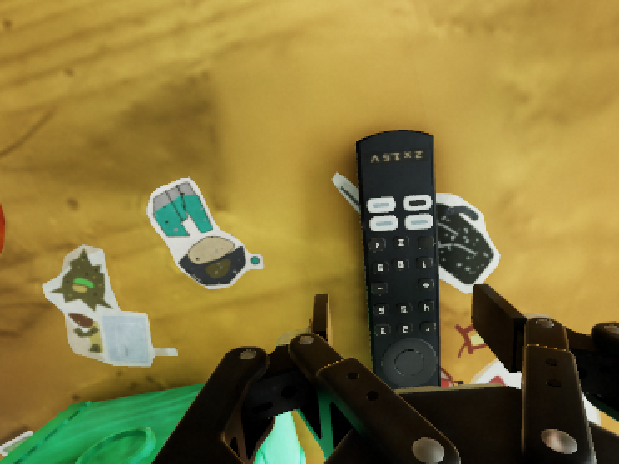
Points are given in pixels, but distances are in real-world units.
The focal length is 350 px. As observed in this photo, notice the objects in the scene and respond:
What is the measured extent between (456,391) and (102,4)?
21.2 centimetres

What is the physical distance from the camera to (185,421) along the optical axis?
3.32 inches

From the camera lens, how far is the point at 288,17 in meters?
0.162

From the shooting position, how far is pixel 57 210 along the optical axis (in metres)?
0.193

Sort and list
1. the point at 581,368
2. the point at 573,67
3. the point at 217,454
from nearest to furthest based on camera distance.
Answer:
the point at 217,454
the point at 581,368
the point at 573,67

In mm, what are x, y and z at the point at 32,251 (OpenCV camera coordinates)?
(-146, 11, 199)

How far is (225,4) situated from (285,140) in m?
0.064

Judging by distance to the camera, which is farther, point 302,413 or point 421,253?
point 421,253

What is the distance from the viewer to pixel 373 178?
0.522 ft

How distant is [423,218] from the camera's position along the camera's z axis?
159 millimetres

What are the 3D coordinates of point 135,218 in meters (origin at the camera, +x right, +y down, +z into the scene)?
(-0.089, -0.007, 0.190)

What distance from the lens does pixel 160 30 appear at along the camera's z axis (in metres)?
0.169

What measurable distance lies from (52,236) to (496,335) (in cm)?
22.2

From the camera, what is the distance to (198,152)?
0.587 feet

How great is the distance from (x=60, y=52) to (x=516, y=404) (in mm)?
229

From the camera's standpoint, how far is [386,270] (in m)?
0.165

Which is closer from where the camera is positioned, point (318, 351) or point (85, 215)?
point (318, 351)

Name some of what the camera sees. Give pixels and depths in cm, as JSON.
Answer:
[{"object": "black remote control", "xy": [381, 158], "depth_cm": 15.7}]
